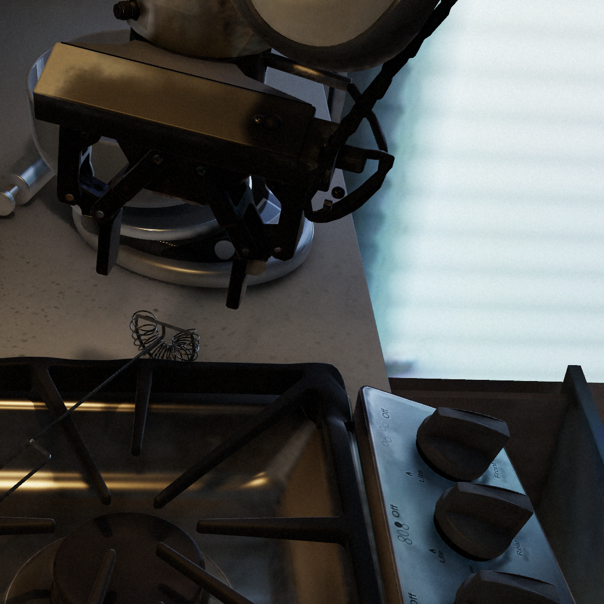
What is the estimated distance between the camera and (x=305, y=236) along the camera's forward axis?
1.208 meters

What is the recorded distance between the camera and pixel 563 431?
2.005 metres

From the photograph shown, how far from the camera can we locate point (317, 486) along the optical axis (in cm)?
101.4

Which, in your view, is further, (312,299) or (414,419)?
(312,299)

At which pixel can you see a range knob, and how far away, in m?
(474, 434), 1.013 m

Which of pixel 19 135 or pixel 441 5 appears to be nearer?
pixel 441 5

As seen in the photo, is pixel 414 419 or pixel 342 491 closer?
pixel 342 491

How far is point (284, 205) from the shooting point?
2.842 feet

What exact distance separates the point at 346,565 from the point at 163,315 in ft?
0.896

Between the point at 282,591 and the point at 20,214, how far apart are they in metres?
0.395

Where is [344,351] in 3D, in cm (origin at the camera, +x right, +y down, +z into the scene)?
(3.0, 3.5, 113.2)

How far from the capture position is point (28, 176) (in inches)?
47.70

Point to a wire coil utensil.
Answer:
(174, 343)

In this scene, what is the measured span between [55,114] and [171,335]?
0.378 metres

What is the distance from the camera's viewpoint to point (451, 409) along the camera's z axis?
39.80 inches

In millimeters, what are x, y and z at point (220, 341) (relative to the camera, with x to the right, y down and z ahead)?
(-58, 28, 1124)

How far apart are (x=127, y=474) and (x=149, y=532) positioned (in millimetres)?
91

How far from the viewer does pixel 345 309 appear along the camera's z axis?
1.170 metres

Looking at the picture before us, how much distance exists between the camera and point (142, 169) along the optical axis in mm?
868
